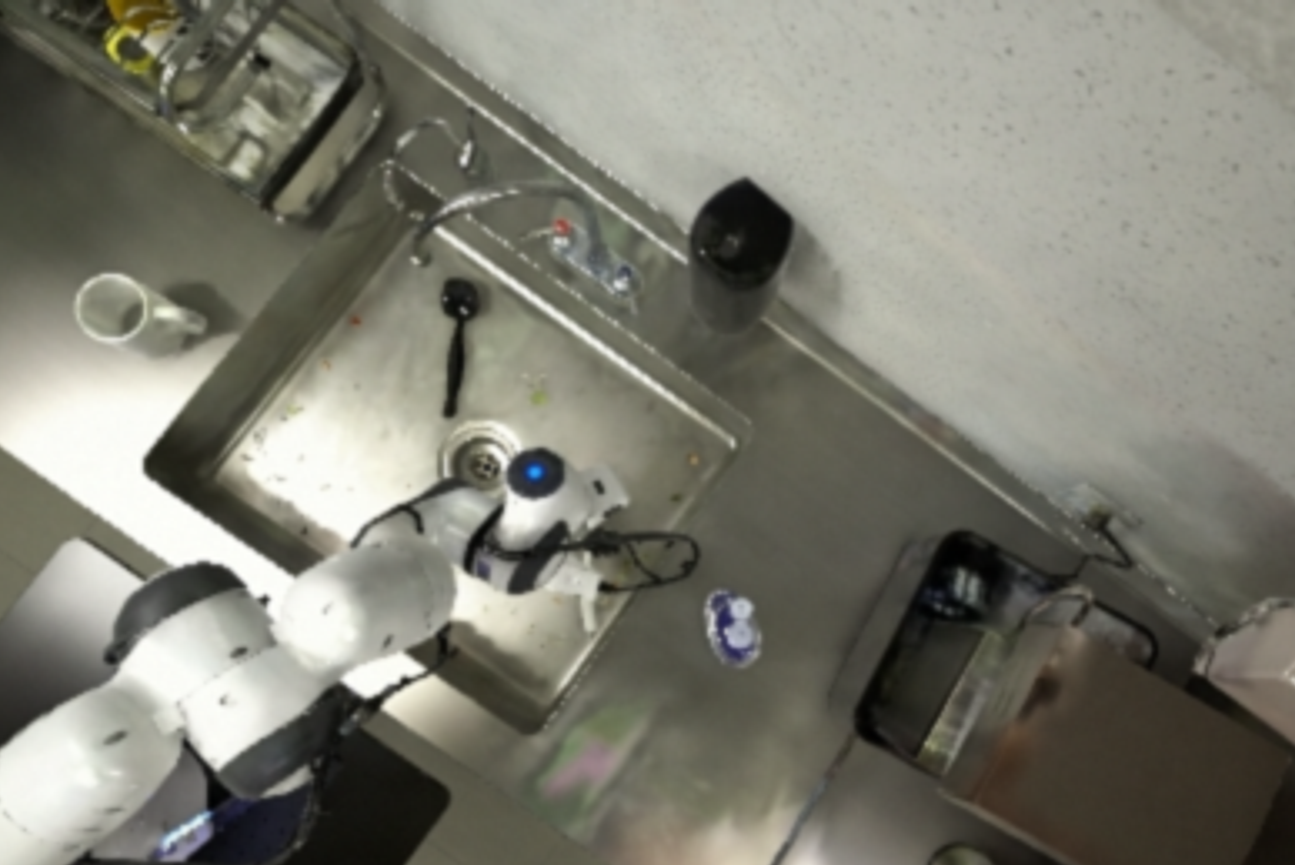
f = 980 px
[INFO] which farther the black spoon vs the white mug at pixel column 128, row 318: The black spoon
